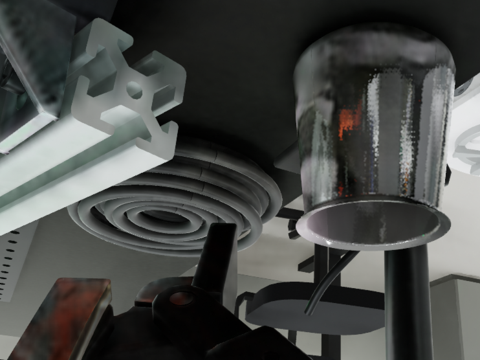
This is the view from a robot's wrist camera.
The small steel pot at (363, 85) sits 5.6 centimetres from the gripper's fingertips.
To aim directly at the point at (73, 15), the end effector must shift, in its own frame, up.
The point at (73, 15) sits 12.6 centimetres from the gripper's fingertips.
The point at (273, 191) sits 15.2 centimetres from the gripper's fingertips.
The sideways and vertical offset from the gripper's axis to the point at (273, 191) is 3.7 centimetres to the left and 3.9 centimetres down.
